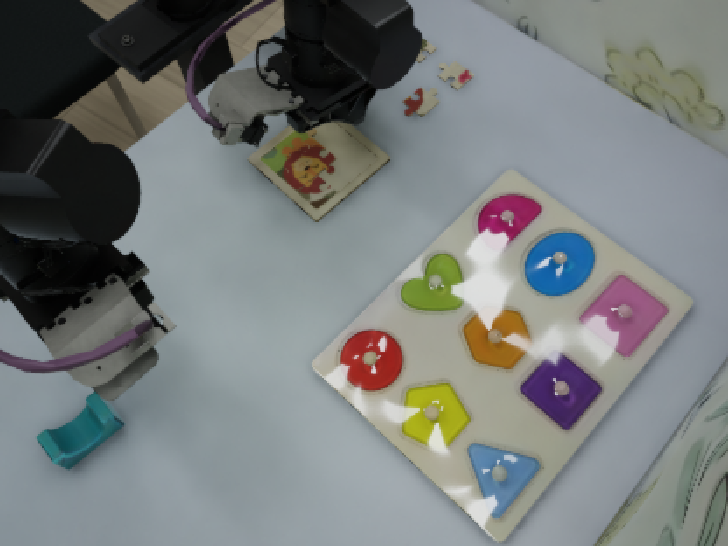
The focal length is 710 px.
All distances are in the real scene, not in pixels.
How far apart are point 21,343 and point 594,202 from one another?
0.58 meters

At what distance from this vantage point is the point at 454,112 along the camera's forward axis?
0.79 m

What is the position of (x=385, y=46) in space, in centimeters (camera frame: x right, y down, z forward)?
(1.7, -17.2, 53.6)

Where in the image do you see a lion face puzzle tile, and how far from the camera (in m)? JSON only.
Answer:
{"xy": [296, 182], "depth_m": 0.748}

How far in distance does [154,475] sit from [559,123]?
545mm

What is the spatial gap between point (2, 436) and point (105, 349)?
33.0 cm

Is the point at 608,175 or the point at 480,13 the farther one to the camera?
the point at 480,13

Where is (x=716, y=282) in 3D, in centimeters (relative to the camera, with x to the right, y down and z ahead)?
(34.6, 0.9, 69.2)

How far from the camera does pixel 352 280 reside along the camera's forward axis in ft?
2.31

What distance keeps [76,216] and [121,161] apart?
0.04 metres

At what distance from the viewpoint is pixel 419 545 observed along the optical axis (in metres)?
0.60

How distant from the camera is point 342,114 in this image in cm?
72.1

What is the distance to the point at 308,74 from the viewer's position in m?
0.64

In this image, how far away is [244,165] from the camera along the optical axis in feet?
2.51

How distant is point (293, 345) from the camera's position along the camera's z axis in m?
0.68

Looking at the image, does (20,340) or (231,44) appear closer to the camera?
(20,340)

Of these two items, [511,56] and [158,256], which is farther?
[511,56]

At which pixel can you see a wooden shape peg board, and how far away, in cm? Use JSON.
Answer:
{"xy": [508, 399], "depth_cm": 63.5}

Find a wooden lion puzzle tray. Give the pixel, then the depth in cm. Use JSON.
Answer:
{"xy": [349, 170], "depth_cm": 75.5}

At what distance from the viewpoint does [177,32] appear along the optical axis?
2.725 ft
